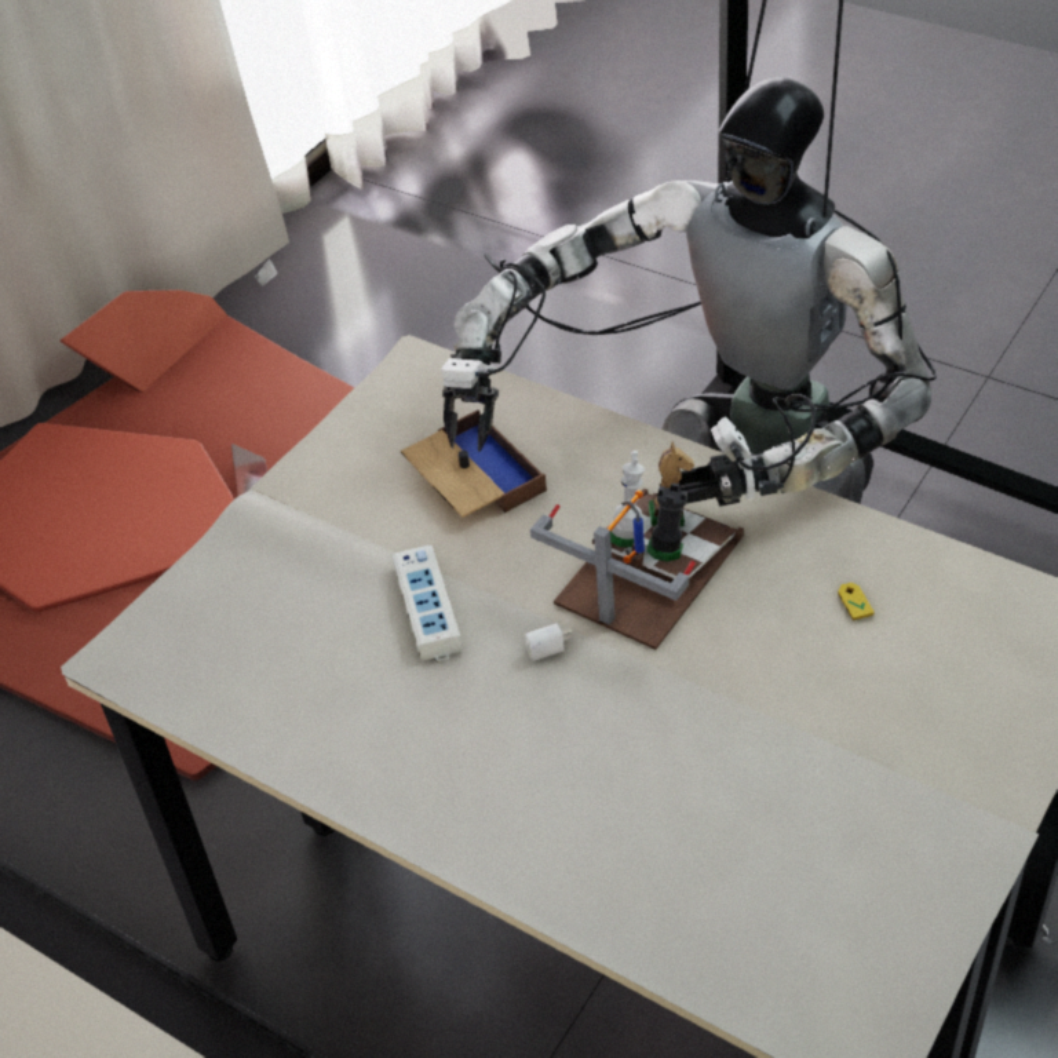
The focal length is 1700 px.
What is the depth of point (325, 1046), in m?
2.711
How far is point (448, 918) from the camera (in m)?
2.856
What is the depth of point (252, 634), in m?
2.291
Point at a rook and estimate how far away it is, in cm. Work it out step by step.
Position in the image: (670, 539)
Edges: (664, 552), (673, 483)
Size in the image = √((673 − 664)² + (552 − 483)²) = 70 px
Physical size ≈ 9.2 cm
Distance from the camera = focal length × physical size ÷ size in the image = 1700 × 9.2 ÷ 70 = 223.4 cm
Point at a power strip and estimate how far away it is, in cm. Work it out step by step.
Position in the image: (424, 609)
Edges: (406, 610), (449, 598)
Size in the image = √((449 − 406)² + (610 − 598)²) = 45 px
Physical size ≈ 5.9 cm
Distance from the camera = focal length × physical size ÷ size in the image = 1700 × 5.9 ÷ 45 = 222.9 cm
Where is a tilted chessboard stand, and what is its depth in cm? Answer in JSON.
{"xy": [620, 595], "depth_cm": 228.2}
